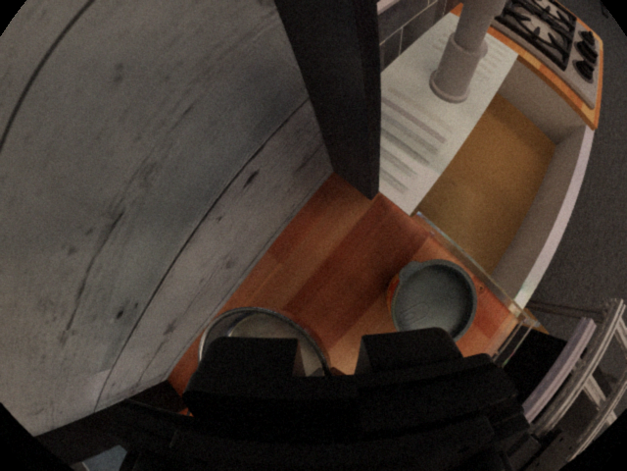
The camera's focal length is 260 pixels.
Checking: how far is the tap spout at <480, 19> from my camera right now in meters? Roughly is fine. Digits only. 0.12
Estimate the real-world distance between the point at <68, 360> and the tap spout at <480, 19>. [meters] Roughly is fine. Digits only. 0.36
The point at <409, 447> nearer to the lens than the point at <573, 301>? Reply YES or NO. YES.
The point at <264, 27> — depth in meters? Roughly is fine. Digits only. 0.07
Nearer to camera: the point at <141, 285>, or the point at <103, 218>? point at <103, 218>
What's the distance from my viewpoint to the point at <194, 215> in meters? Roughly is fine. Digits only. 0.12
In this photo, does the point at <68, 360> lie less than 0.04 m from the point the shot was taken from? Reply YES or NO. NO.
